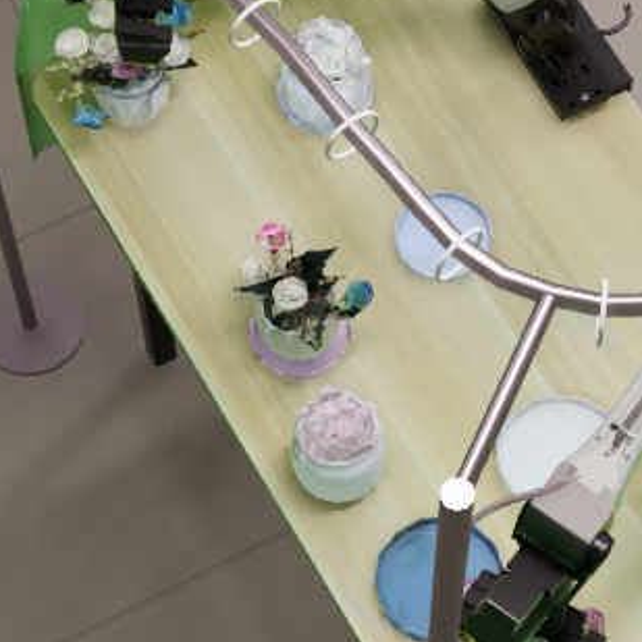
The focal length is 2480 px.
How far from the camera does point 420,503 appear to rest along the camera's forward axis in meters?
2.72

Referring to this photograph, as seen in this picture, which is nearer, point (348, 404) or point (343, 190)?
point (348, 404)

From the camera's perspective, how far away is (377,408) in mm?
2767

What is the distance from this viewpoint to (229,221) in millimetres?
2873

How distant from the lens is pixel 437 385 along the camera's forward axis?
109.37 inches

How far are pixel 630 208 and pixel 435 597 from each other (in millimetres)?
1243

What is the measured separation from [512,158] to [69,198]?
3.364ft

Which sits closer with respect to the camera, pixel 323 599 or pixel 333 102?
pixel 333 102

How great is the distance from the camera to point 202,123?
293.1 cm

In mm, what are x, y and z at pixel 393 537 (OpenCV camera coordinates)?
(79, 234, 2682)

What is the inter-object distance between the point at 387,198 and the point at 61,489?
87.2cm

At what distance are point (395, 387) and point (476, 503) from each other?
165 mm

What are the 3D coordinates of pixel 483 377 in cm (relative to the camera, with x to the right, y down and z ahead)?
(18.2, 6.3, 278.2)

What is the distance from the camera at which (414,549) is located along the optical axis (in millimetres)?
2690

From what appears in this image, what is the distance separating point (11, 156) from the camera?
3.77 meters

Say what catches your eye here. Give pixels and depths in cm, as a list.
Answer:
- white marbled pot [100, 69]: 283.8 cm

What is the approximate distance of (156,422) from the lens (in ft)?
11.71

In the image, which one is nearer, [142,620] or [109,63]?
[109,63]
